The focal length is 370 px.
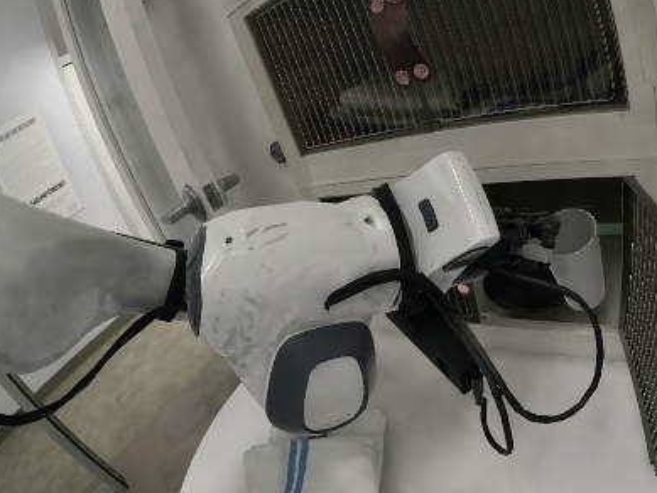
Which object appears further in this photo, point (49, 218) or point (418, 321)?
point (418, 321)

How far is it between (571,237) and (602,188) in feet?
0.839

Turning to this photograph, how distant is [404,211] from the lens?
0.241m

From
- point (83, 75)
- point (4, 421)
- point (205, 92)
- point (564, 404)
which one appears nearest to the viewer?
point (4, 421)

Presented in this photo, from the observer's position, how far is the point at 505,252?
0.278m

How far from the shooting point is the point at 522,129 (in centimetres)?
29.3

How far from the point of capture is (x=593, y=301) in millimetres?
344

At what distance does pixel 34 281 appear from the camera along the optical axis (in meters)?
0.157

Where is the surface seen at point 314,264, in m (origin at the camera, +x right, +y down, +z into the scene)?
(-0.008, 0.010, 0.212)

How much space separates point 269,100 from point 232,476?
52.1cm

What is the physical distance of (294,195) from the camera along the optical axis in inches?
41.31

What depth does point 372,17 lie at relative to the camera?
311 millimetres

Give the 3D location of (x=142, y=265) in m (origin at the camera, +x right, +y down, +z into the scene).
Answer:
(-0.146, 0.016, 0.269)

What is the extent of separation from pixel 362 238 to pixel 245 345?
96 millimetres

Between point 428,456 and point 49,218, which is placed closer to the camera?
point 49,218

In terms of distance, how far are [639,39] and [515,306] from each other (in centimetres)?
41.0

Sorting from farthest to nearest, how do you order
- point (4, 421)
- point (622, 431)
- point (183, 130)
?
1. point (183, 130)
2. point (622, 431)
3. point (4, 421)

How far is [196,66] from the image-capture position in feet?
3.242

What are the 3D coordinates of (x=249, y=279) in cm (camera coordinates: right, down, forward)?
(-4.3, 1.8, 20.1)

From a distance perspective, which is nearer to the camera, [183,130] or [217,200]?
[183,130]

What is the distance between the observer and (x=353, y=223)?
0.233 meters

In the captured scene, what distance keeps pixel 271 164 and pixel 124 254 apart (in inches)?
32.32

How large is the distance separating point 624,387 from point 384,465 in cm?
30.3
